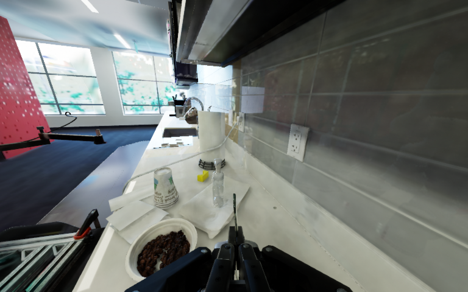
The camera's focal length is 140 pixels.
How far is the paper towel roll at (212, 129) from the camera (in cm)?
76.6
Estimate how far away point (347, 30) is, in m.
0.317
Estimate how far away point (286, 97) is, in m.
0.508
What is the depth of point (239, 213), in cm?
52.2
